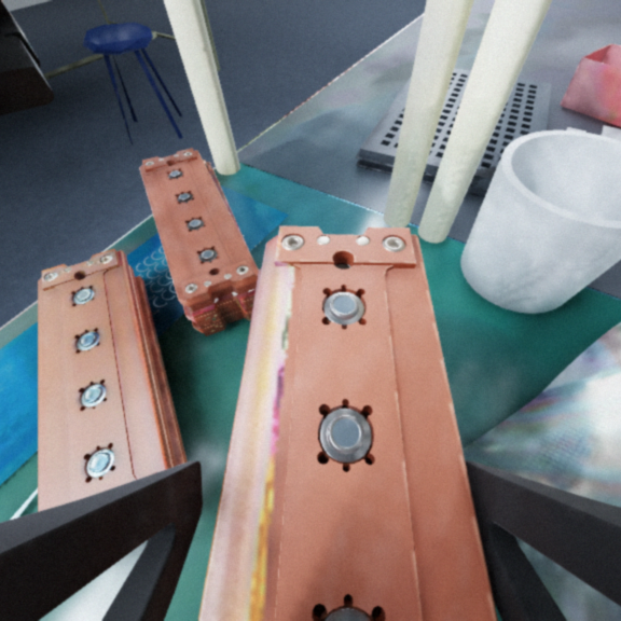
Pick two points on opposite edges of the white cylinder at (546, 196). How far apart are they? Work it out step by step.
Physical size ≈ 11.1 cm
Endpoints: (507, 145), (604, 271)
Size in pixels = √((604 - 507)² + (271 - 145)²) = 159 px
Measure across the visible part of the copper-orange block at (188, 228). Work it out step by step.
Physical size ≈ 5.9 cm
Endpoints: (160, 238), (230, 214)
Size in pixels = √((230 - 160)² + (238 - 214)²) = 74 px
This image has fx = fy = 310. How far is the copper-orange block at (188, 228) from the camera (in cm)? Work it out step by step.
Depth = focal length × physical size / size in pixels = 310 × 5.9 / 74 = 24.7 cm
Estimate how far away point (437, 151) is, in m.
0.364
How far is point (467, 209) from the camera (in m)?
0.340
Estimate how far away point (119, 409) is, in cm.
17.6
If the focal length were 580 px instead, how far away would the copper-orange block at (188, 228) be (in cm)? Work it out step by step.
Depth = focal length × physical size / size in pixels = 580 × 5.9 / 74 = 46.2 cm
